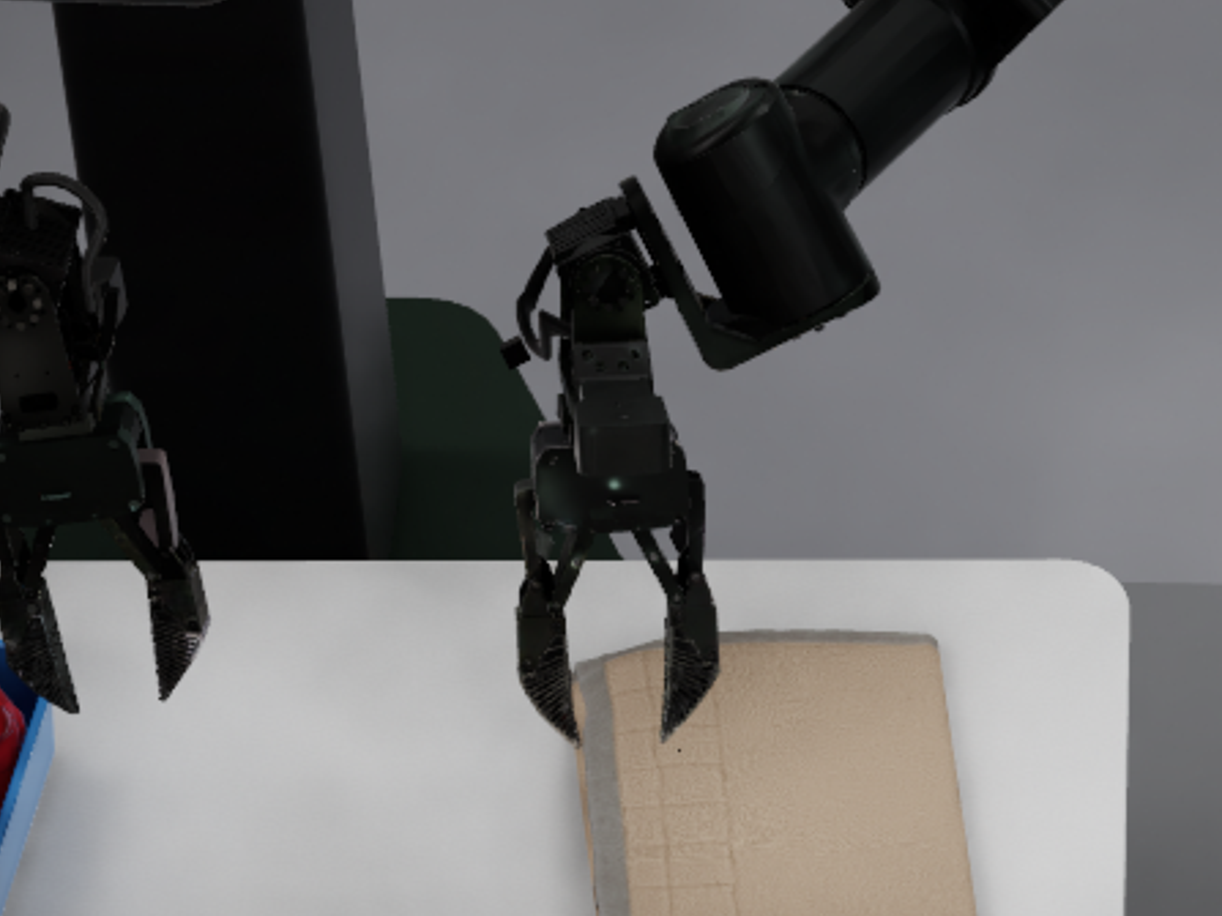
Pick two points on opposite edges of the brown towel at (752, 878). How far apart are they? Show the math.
Real size ≈ 20.5 cm
Edges: (593, 897), (967, 854)
Size in pixels = √((967 − 593)² + (897 − 854)²) = 376 px
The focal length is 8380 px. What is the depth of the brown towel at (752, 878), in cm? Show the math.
Distance from the camera = focal length × real size ÷ size in pixels = 8380 × 20.5 ÷ 376 = 456.9 cm
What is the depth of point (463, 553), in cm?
535.6
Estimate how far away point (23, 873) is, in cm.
455.1
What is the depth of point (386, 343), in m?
5.322
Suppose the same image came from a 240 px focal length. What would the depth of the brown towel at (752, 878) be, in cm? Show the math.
Distance from the camera = focal length × real size ÷ size in pixels = 240 × 20.5 ÷ 376 = 13.1 cm
